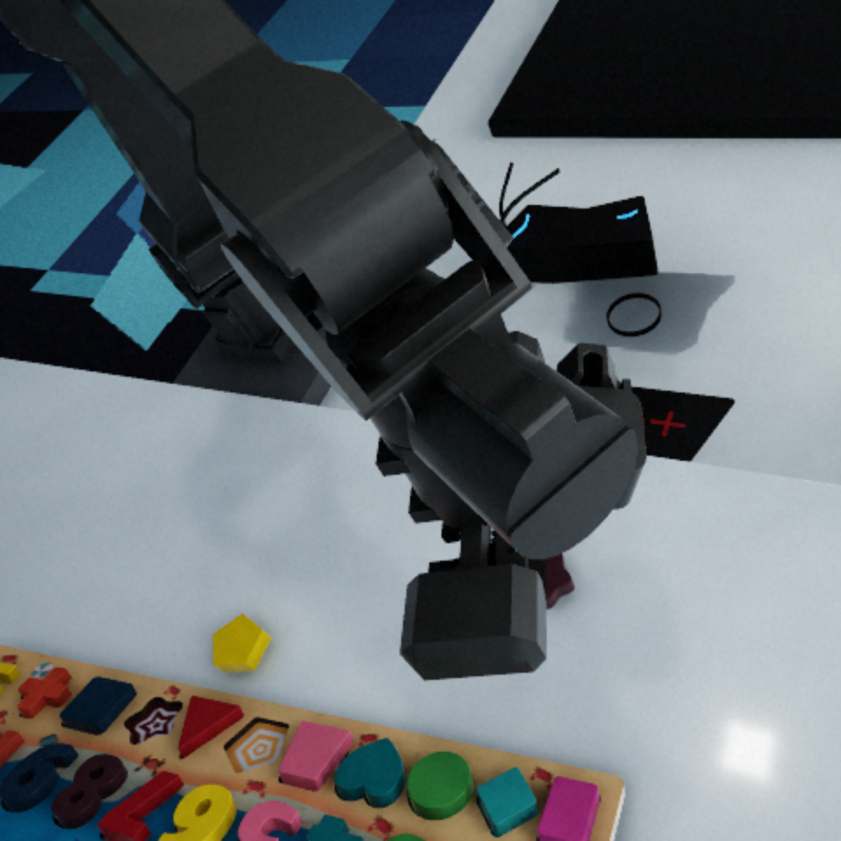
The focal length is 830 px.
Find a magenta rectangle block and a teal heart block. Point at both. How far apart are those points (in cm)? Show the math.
Magenta rectangle block: pixel (565, 817), depth ≈ 39.6 cm
Teal heart block: pixel (382, 780), depth ≈ 42.7 cm
Difference across the image ≈ 9.2 cm
Depth difference = 42.7 - 39.6 = 3.1 cm
Total distance = √(difference across the image² + depth difference²) = √(9.2² + 3.1²) = 9.7 cm
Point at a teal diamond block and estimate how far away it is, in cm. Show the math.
Location: (517, 798)
Edge pixels: (494, 778), (519, 825)
Apparent size = √((519 - 494)² + (825 - 778)²) = 53 px
True size ≈ 2.5 cm
Depth = focal length × true size / apparent size = 830 × 2.5 / 53 = 39.2 cm
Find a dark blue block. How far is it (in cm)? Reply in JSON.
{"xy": [100, 699], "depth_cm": 50.2}
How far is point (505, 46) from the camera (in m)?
0.99
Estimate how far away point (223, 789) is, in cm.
43.6
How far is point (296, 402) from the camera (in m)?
0.68
